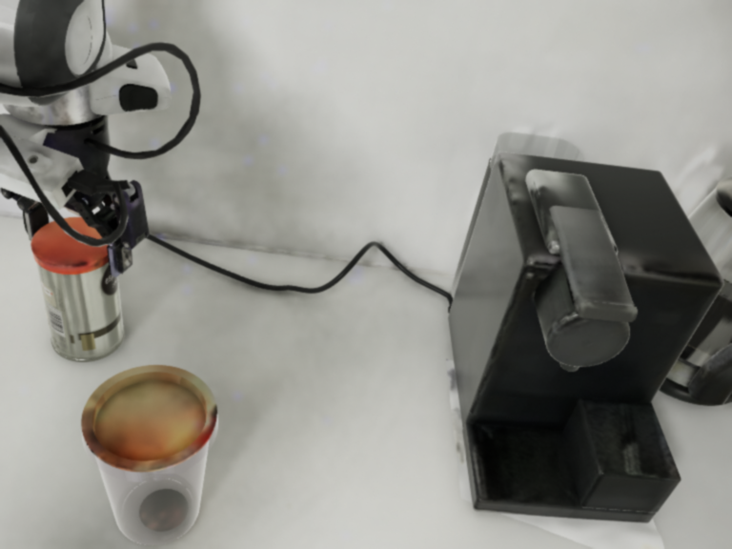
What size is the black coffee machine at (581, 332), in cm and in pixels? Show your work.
Actual size: about 34.5 cm
Endpoints: (559, 517), (602, 164)
Size in pixels = sqrt((602 - 559)^2 + (517 - 164)^2) = 356 px
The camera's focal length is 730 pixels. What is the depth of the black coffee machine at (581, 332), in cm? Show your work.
Distance = focal length * actual size / size in pixels = 730 * 34.5 / 356 = 70.7 cm
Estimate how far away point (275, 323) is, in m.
0.840
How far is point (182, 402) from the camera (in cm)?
58.1
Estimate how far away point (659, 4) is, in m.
0.715
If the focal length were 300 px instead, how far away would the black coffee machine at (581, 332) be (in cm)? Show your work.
Distance = focal length * actual size / size in pixels = 300 * 34.5 / 356 = 29.1 cm
